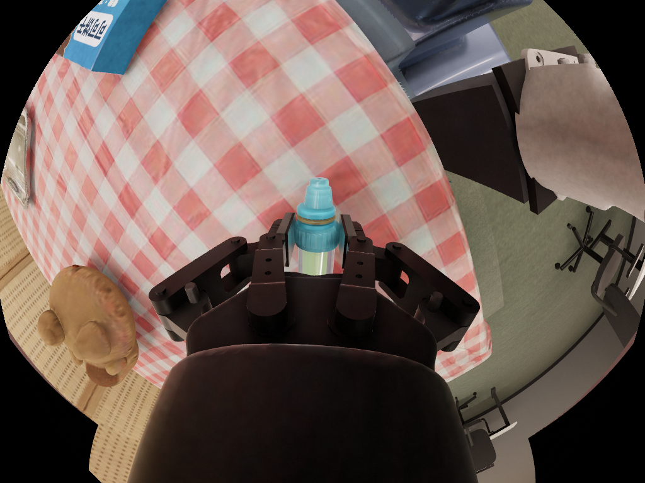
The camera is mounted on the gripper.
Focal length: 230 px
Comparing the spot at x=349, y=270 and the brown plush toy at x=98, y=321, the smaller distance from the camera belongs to the spot at x=349, y=270.
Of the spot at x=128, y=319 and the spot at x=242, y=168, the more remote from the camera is the spot at x=128, y=319.
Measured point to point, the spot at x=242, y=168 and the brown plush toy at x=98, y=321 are 0.244 m apart.
